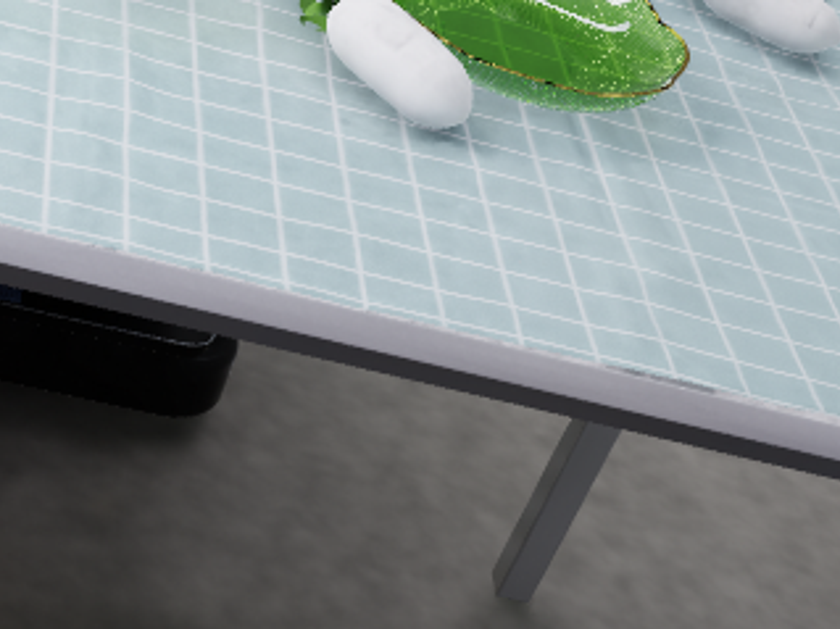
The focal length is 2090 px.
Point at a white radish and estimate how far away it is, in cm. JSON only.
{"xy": [393, 69], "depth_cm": 137.8}
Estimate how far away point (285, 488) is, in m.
2.317
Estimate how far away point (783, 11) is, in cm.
164.8
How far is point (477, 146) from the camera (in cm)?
139.6
